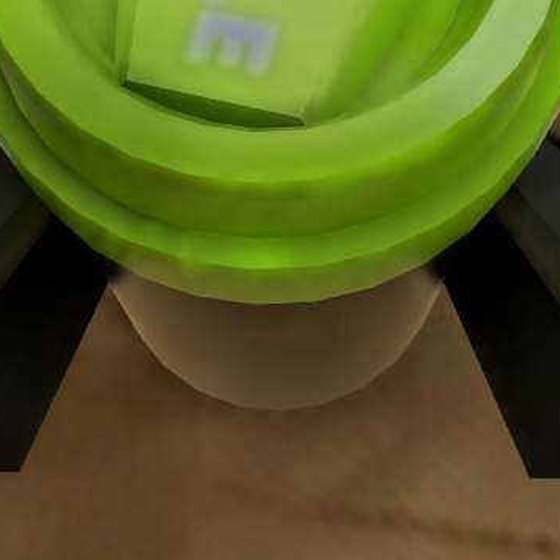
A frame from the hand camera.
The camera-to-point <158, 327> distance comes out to 4.0 inches.
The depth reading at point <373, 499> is 6.0 inches.
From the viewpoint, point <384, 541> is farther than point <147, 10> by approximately 3.3 inches.
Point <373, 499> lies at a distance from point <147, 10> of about 4.2 inches.
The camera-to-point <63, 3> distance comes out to 2.7 inches.
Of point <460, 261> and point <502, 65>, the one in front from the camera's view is point <502, 65>.
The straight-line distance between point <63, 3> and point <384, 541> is 4.3 inches.
